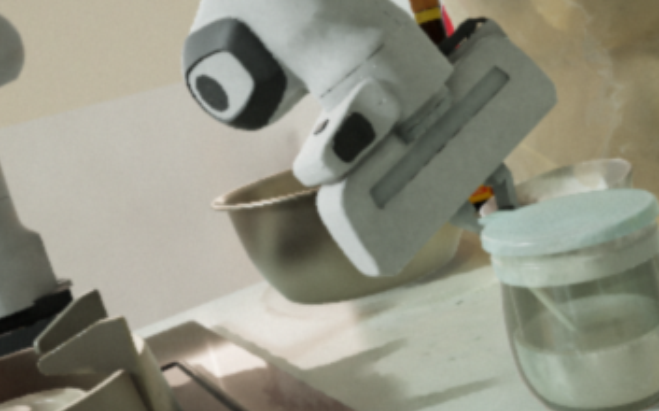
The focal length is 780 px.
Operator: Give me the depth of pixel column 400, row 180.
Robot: Roughly 53.0 centimeters.
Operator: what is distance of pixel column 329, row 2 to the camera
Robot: Depth: 49.6 centimeters.
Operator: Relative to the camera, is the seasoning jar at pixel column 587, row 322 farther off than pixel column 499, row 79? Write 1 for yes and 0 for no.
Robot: 0
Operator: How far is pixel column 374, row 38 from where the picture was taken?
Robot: The camera is 50.3 centimeters from pixel column 374, row 38.
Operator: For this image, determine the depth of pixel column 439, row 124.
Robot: Roughly 54.4 centimeters.
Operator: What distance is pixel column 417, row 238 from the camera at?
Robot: Somewhere near 52.7 centimeters.
